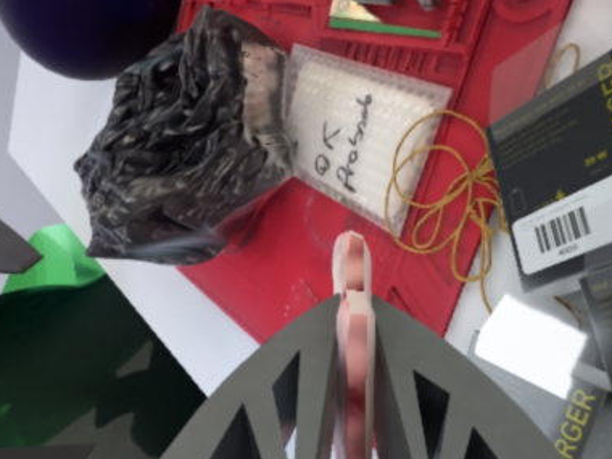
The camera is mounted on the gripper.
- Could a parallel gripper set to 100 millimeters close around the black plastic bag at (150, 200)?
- no
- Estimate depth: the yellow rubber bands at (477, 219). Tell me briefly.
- I'd estimate 341 millimeters.
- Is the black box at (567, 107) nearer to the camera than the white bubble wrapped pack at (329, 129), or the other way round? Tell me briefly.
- The black box is closest.
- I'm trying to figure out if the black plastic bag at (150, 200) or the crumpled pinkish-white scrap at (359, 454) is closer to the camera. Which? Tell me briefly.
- the crumpled pinkish-white scrap
